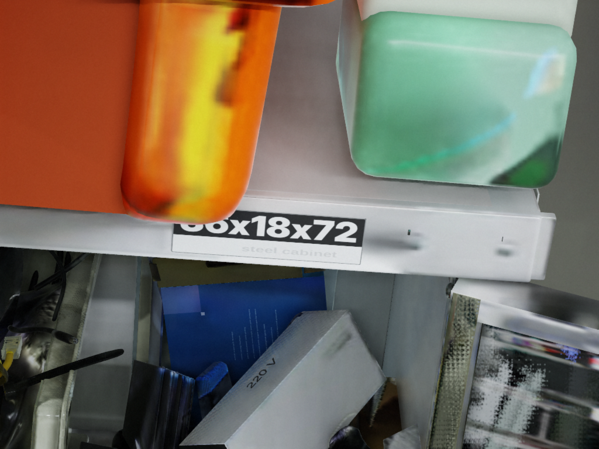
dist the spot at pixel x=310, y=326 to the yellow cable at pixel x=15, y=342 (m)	0.204
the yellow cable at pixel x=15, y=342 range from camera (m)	1.140
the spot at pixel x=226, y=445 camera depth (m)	1.091
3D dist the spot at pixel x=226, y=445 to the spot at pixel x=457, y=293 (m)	0.342
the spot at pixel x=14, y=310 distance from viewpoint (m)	1.174
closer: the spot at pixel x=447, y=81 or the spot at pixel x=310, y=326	spot at pixel x=447, y=81
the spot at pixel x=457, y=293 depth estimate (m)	0.791
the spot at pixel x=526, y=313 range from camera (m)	0.782
